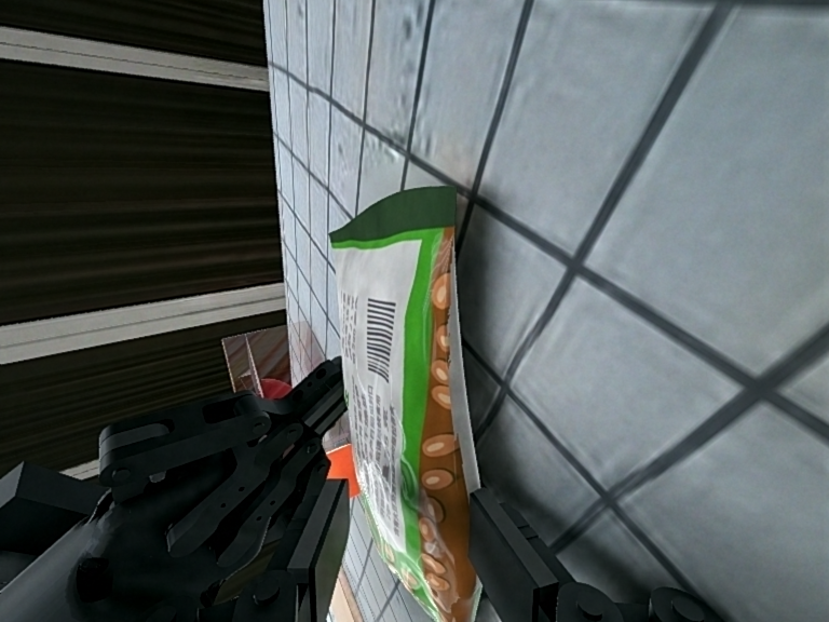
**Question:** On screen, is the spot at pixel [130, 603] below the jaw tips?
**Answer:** Yes.

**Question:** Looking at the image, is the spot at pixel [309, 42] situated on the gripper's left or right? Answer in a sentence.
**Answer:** Measured against the claw, the spot at pixel [309, 42] lies left.

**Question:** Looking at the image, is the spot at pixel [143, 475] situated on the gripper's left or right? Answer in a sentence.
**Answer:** Measured against the claw, the spot at pixel [143, 475] lies left.

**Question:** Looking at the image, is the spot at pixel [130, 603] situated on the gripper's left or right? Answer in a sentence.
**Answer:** Measured against the claw, the spot at pixel [130, 603] lies left.

